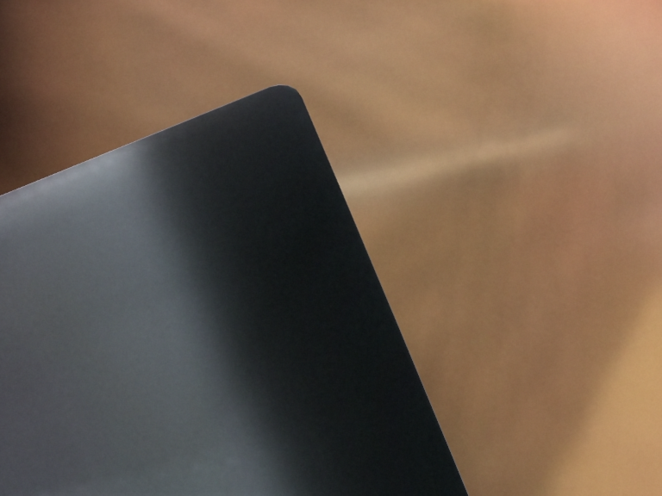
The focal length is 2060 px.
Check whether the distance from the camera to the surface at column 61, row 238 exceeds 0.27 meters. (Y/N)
Y.

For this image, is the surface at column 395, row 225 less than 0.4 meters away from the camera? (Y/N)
N.

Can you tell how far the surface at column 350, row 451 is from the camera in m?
Approx. 0.496 meters.

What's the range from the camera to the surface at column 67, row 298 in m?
Approx. 0.528 meters.

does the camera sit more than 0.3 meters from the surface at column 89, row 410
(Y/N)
Y.

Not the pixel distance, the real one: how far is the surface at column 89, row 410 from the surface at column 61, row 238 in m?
Approx. 0.057 meters.

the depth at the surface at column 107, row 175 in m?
Approx. 0.555 meters.

